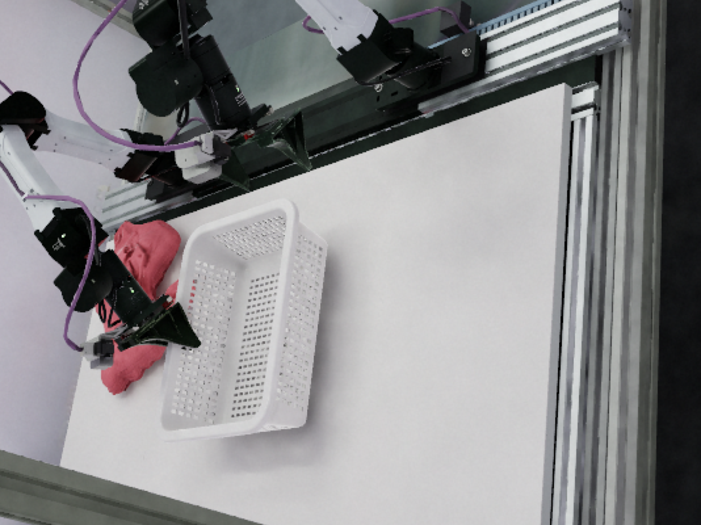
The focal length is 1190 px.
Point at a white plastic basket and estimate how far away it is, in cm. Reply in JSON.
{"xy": [264, 420], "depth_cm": 163.8}
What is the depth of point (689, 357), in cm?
217.0
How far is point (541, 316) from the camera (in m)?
1.473
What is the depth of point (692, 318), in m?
2.194
